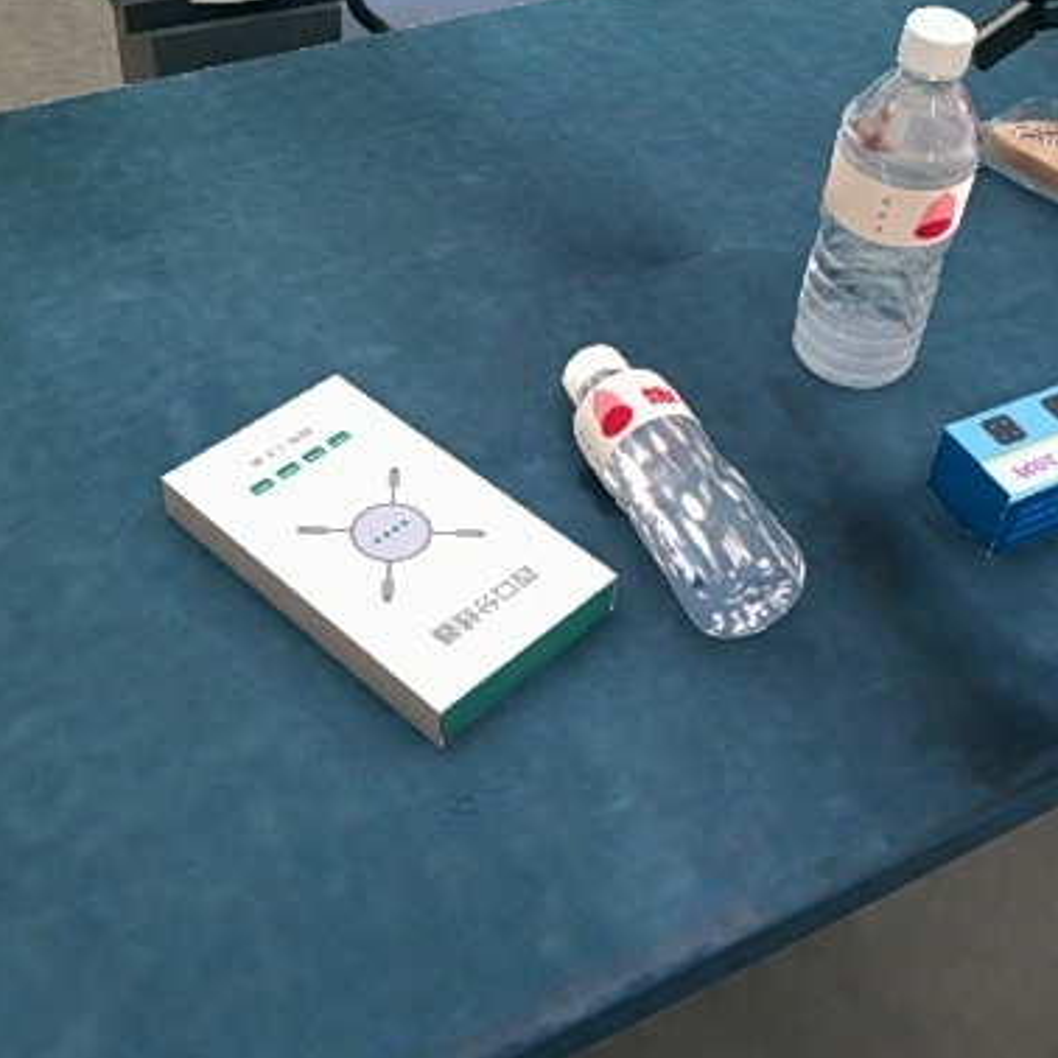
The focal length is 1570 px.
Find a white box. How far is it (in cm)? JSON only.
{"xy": [314, 508], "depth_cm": 72.4}
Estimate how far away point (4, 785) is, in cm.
63.2
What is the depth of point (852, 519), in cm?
77.0
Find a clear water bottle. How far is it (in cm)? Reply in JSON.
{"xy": [916, 135], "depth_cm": 73.4}
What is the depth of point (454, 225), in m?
0.943
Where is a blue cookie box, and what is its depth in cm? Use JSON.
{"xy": [1048, 443], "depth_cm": 75.5}
